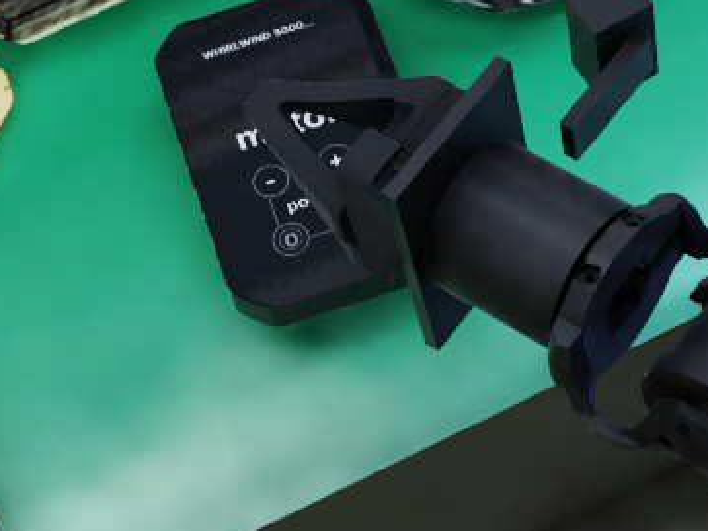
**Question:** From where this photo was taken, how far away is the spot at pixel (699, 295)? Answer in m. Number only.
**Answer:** 0.698

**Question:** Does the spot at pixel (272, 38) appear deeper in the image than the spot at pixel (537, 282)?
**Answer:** Yes.

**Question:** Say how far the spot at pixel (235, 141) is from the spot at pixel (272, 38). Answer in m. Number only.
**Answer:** 0.053

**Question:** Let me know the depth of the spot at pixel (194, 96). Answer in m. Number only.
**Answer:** 0.903

